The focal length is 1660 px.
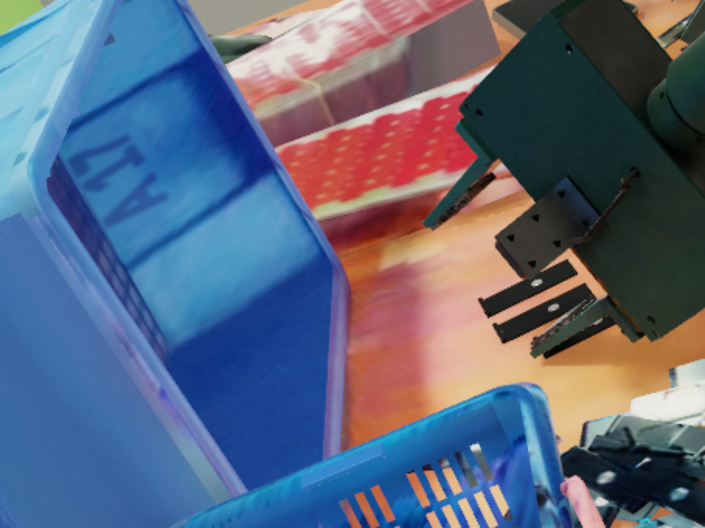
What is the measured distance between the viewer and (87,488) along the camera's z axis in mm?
749

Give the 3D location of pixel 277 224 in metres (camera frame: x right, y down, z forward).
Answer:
(-0.046, -0.024, 1.023)

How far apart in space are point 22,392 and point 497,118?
25.9cm

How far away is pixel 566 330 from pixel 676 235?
0.375ft

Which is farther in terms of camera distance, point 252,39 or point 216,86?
point 252,39

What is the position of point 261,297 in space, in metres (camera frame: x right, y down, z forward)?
(-0.057, 0.021, 1.049)

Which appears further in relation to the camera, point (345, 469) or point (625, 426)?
point (625, 426)

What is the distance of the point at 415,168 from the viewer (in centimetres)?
110.4

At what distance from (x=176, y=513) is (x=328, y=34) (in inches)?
25.86

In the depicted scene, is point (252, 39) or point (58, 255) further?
point (252, 39)

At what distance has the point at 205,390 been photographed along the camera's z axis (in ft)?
3.267

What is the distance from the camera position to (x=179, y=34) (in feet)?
3.170

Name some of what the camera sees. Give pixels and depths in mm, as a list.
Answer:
- blue crate (128, 166): 1011 mm

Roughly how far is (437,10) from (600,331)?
1.498 ft

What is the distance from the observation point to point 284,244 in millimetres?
1029

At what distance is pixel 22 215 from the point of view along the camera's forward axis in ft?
2.191

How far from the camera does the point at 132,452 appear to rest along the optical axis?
73.7cm

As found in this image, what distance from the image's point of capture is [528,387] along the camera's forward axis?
0.691 meters
